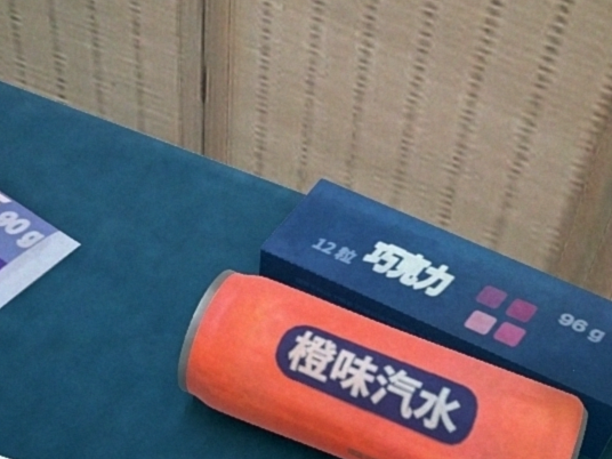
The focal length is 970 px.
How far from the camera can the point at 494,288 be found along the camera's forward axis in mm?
416

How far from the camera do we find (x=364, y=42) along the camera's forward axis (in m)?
1.082

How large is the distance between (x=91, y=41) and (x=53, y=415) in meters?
0.937

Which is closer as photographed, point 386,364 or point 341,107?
point 386,364

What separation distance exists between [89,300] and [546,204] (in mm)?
753

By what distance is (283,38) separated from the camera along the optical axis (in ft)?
3.723

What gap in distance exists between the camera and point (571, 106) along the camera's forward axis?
1.002 metres

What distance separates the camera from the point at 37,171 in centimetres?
50.1

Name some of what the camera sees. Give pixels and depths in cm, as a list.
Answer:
- orange soda can (370, 395): 35.8 cm

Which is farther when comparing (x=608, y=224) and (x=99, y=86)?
(x=99, y=86)

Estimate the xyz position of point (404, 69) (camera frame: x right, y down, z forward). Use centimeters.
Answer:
(11.0, -17.8, 107.7)

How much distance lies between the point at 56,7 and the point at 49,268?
2.854ft

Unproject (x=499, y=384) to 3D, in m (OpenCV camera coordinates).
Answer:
(0.072, 0.057, 0.361)

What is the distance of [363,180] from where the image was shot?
3.986 ft

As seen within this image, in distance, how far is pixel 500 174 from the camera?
110.2 centimetres

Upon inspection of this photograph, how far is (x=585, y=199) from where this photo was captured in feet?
3.481

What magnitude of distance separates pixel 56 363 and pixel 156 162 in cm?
13.6

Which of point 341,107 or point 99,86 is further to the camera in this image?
point 99,86
